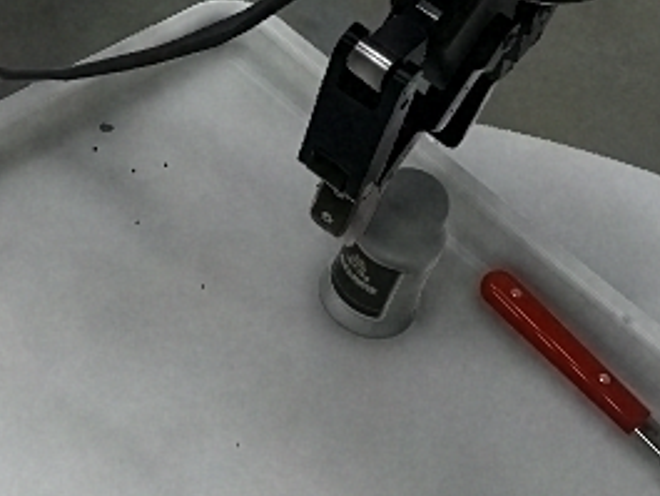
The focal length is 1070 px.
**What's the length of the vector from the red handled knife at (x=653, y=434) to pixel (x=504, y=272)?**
around 3.4 inches

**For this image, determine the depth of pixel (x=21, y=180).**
around 18.0 inches

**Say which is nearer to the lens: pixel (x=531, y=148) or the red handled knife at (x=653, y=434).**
the red handled knife at (x=653, y=434)

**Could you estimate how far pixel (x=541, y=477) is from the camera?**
around 17.2 inches

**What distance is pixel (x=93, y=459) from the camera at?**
around 15.4 inches

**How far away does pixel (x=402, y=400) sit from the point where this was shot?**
around 17.4 inches

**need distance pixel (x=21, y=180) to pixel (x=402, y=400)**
around 7.3 inches

